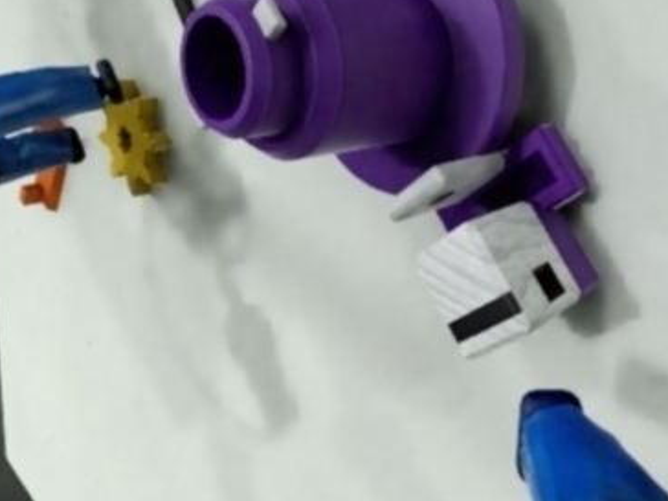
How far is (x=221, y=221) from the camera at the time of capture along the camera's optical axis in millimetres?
317

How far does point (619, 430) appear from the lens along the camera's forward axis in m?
0.184

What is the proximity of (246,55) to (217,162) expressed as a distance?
0.178 metres

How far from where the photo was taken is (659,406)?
17.2 cm

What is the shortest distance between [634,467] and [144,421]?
40.6 centimetres

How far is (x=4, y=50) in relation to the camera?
1.514ft

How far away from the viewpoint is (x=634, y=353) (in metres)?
0.174

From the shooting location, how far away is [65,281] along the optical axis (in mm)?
485

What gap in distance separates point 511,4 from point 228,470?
0.309 metres

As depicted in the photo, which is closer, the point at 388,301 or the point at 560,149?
the point at 560,149

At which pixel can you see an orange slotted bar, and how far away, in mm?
[50, 193], 449 mm

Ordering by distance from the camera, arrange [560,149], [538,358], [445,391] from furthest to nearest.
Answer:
[445,391] > [538,358] > [560,149]

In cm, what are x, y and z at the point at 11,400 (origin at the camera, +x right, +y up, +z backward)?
(-30.6, -14.4, -65.9)

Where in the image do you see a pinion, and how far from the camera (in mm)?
[142, 138], 331 mm

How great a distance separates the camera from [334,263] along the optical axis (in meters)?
0.262

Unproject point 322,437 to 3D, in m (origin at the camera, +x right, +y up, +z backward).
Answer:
(-0.004, -0.088, -0.299)

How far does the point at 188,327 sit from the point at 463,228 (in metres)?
0.249

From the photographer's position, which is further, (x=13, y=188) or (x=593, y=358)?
(x=13, y=188)

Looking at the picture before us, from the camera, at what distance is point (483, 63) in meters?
0.158
